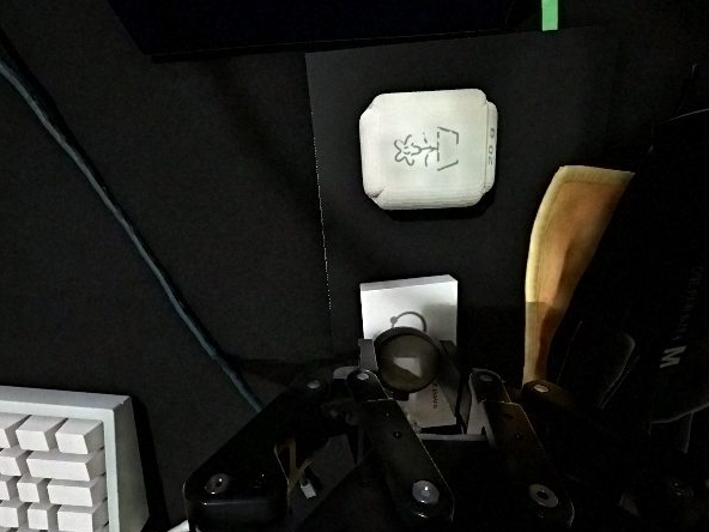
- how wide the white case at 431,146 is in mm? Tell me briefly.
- Probably around 57 mm.
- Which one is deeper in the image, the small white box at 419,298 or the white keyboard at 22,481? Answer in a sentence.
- My answer is the white keyboard.
